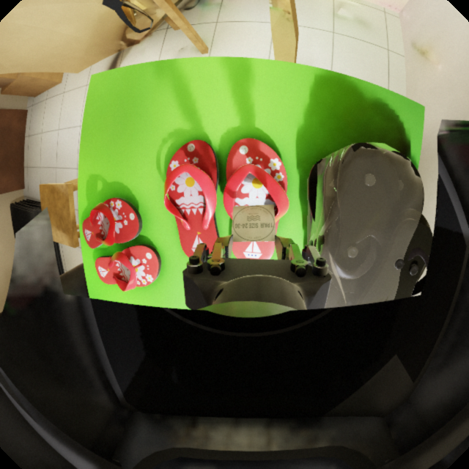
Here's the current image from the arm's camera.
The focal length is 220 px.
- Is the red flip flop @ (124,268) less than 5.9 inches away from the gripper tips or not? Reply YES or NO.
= NO.
